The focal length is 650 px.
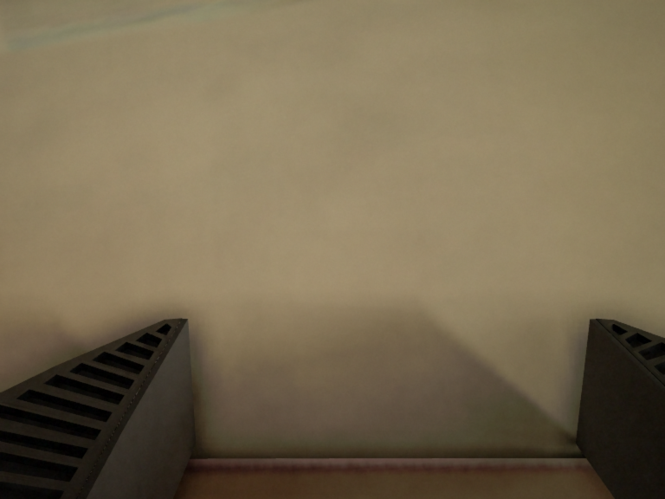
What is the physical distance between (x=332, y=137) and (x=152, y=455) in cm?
8.0

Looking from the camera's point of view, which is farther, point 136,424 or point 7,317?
point 7,317

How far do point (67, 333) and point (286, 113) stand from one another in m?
0.07

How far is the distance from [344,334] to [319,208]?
0.03m

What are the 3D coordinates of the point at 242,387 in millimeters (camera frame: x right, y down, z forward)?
(-19, 29, 134)

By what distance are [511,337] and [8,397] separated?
9.5cm

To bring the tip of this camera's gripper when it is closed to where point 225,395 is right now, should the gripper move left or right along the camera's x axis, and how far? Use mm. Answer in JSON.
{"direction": "left", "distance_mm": 33}

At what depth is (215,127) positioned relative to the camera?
0.488ft

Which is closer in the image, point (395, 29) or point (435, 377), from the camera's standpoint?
point (435, 377)

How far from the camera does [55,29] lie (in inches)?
6.10

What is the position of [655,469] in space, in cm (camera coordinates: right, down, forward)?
(5.0, 3.4, 9.9)

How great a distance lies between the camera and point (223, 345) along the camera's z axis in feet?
0.45

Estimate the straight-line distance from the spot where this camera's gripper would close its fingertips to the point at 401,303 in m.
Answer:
0.01

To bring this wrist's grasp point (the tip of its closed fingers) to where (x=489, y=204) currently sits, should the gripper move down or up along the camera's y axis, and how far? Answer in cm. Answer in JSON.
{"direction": "up", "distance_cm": 3.3}

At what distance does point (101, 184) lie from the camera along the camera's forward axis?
14.5cm

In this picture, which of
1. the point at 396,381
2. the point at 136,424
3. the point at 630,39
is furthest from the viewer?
the point at 630,39

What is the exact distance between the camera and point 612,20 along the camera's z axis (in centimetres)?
15.7

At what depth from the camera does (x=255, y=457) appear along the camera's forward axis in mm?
131

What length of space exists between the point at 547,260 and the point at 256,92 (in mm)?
76

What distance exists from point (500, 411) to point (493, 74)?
0.253 feet

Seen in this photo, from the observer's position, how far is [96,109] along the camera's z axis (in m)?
0.15

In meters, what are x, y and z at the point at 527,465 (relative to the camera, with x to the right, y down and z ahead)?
(0.038, 0.042, 0.127)

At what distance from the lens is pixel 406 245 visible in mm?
142

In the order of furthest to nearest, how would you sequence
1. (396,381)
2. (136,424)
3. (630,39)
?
(630,39) > (396,381) > (136,424)

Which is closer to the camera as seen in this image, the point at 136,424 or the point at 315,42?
the point at 136,424

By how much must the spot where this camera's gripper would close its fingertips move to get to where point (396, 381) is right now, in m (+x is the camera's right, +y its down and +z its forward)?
(0.002, 0.004, -0.003)

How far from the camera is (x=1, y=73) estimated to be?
152 mm
